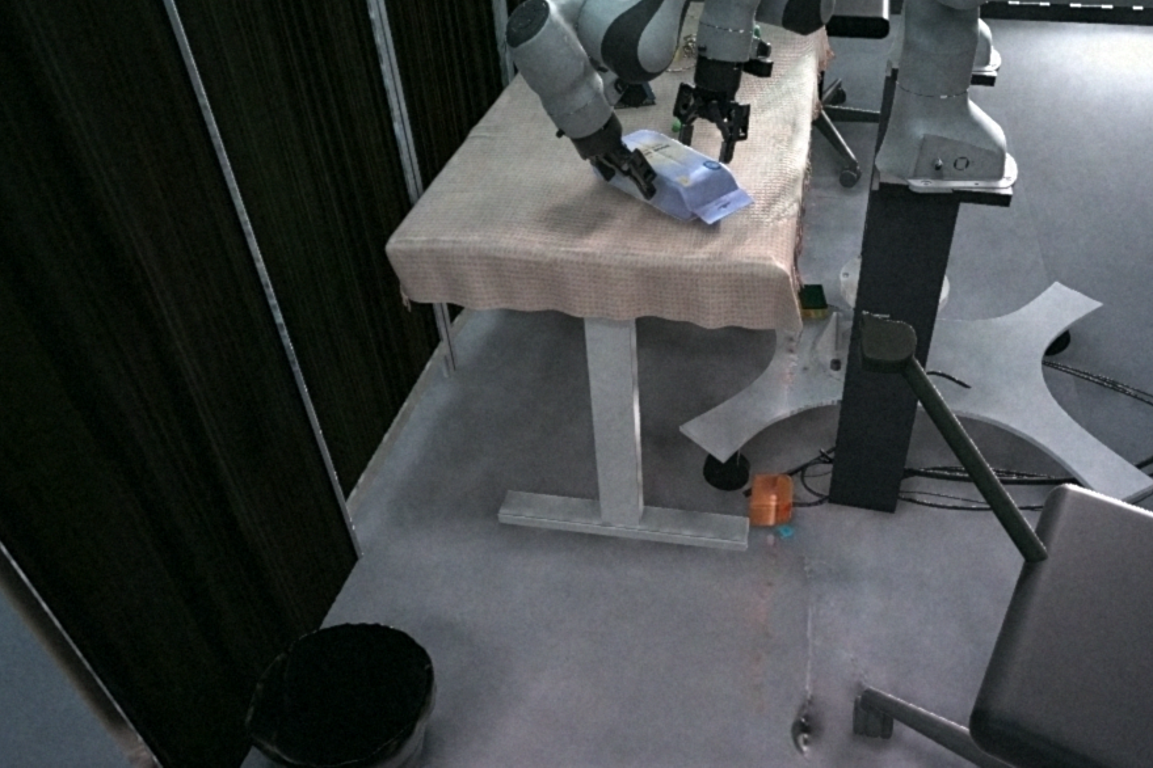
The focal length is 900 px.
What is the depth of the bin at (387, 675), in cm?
137.0
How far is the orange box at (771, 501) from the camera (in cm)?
188.8
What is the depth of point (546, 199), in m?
1.444
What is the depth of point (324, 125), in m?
1.584
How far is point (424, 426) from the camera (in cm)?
212.8
